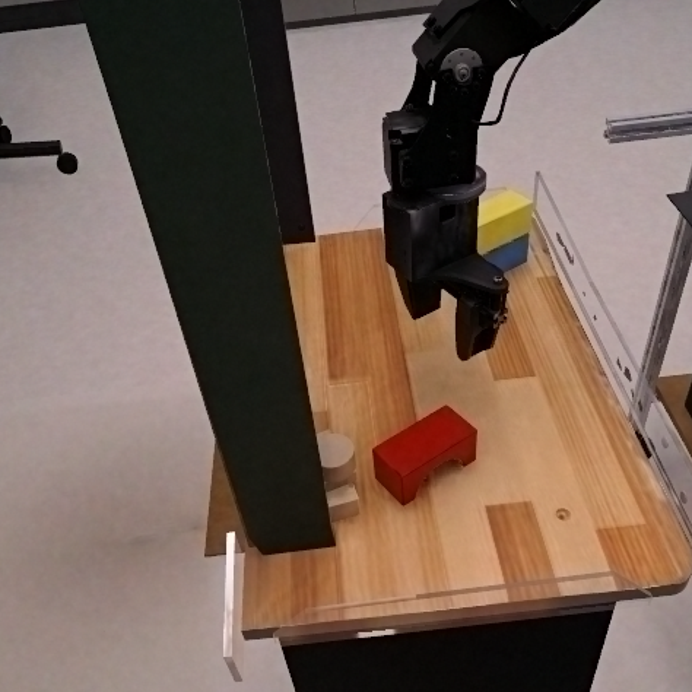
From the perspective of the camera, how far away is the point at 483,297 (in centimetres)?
41.0

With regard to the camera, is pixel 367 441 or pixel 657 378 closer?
pixel 367 441

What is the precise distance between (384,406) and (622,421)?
0.524 feet

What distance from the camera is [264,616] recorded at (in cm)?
38.8

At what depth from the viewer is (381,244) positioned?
66.1 cm

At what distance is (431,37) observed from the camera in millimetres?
357

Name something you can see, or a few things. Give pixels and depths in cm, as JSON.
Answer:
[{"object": "red wooden arch block", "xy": [428, 435], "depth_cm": 43.7}]

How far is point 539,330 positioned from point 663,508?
0.576 ft

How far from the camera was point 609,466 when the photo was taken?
44.4 cm

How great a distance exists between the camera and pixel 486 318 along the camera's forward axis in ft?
1.351

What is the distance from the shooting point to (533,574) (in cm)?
39.2

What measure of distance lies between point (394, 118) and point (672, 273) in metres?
0.616

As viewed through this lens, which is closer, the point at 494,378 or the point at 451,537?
the point at 451,537

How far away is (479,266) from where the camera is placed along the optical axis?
0.411 m

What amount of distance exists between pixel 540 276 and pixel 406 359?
5.90 inches

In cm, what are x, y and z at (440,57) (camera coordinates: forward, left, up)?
(34.3, -4.4, 13.4)

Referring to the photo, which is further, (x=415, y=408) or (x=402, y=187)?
(x=415, y=408)

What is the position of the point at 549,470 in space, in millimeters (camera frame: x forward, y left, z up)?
(446, -128, -79)
